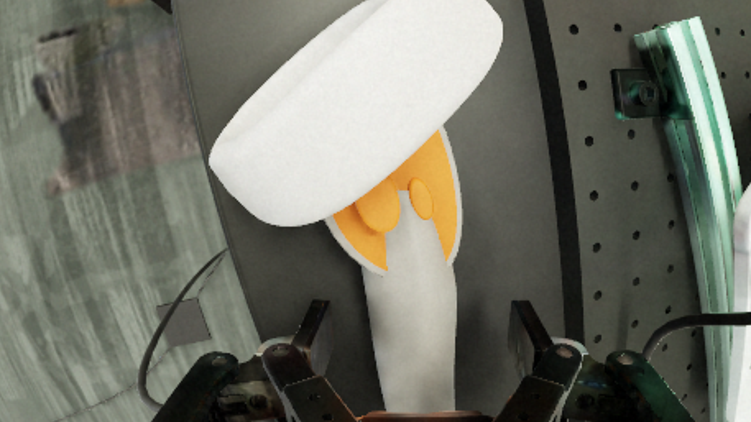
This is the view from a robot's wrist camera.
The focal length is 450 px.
Q1. How far is the spot at pixel (502, 91) from where the fingertips are? Give it in centimeters.
A1. The distance separating the spot at pixel (502, 91) from the fingertips is 10 cm.

Q2. You're looking through the wrist camera. How would you move to aim straight at the spot at pixel (613, 53)? Give it in centimeters.
A2. Aiming the tool tip at the spot at pixel (613, 53) without moving forward requires 9 cm right and 11 cm up.

Q3. So how far away from us is the spot at pixel (613, 53) in this picture? Give it in centimeters.
A3. From the viewpoint of this photo, the spot at pixel (613, 53) is 18 cm away.

